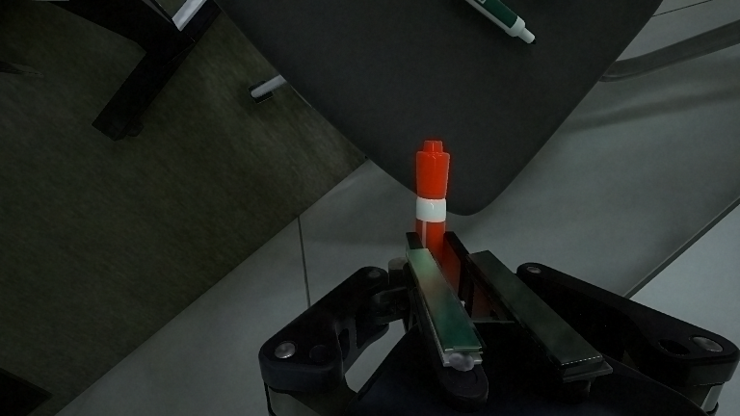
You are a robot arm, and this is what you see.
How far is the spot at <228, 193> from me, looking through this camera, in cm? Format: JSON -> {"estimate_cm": 100.2}
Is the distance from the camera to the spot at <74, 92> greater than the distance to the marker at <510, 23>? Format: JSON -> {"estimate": true}
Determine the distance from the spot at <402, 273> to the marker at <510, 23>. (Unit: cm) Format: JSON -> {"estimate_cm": 29.6}
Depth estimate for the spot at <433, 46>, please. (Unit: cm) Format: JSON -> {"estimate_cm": 29.7}
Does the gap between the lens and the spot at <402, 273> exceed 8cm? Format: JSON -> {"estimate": true}
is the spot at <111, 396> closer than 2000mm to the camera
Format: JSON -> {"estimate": true}
